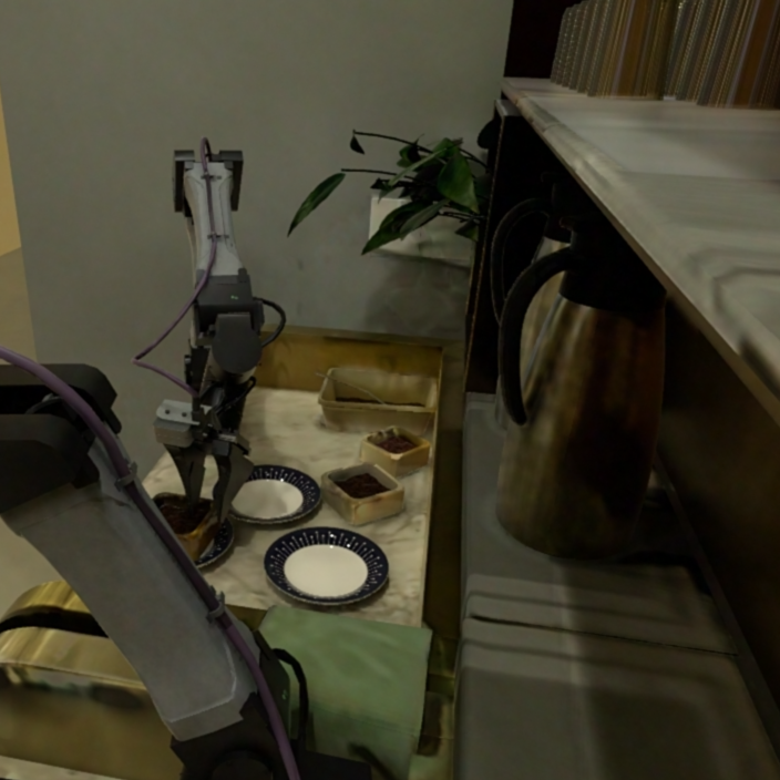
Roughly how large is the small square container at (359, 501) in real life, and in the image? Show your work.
Real size ≈ 10.6 cm
Edges: (325, 502), (399, 483)
Size in pixels = sqrt((399 - 325)^2 + (502 - 483)^2) = 76 px
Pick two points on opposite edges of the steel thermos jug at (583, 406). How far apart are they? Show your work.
Real size ≈ 12.8 cm
Edges: (504, 404), (661, 409)
Size in pixels = sqrt((661 - 504)^2 + (409 - 404)^2) = 157 px
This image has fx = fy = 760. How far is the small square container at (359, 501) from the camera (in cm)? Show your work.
Depth = focal length * real size / size in pixels = 760 * 10.6 / 76 = 106.0 cm
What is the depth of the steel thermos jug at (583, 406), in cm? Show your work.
Depth = focal length * real size / size in pixels = 760 * 12.8 / 157 = 62.0 cm
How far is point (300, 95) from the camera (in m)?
1.248
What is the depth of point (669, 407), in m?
0.846
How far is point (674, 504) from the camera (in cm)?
77.0
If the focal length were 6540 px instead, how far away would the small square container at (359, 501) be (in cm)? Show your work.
Depth = focal length * real size / size in pixels = 6540 * 10.6 / 76 = 912.2 cm
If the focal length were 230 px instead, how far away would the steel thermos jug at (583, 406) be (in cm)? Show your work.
Depth = focal length * real size / size in pixels = 230 * 12.8 / 157 = 18.8 cm
